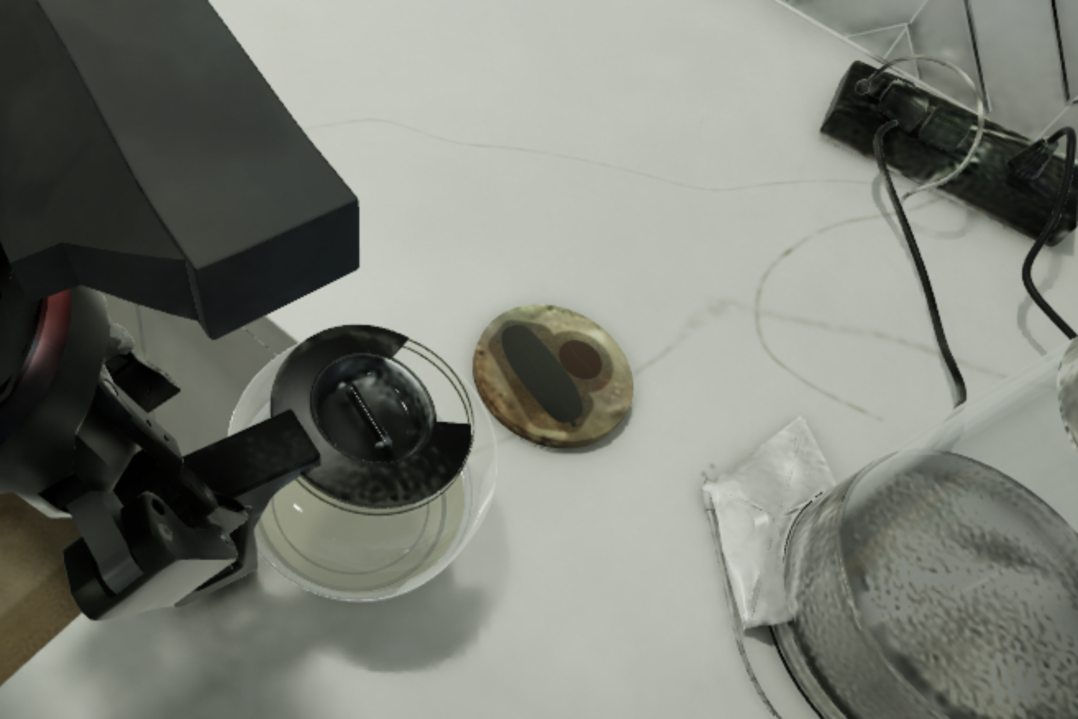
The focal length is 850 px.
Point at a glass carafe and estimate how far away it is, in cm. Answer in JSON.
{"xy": [404, 475], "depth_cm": 35.5}
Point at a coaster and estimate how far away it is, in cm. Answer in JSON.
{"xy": [516, 373], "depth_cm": 51.0}
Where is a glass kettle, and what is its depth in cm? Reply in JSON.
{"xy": [978, 537], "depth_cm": 33.4}
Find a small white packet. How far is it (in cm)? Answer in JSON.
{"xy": [752, 552], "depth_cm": 46.8}
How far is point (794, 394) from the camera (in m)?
0.553
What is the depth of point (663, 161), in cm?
66.7
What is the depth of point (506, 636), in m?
0.426
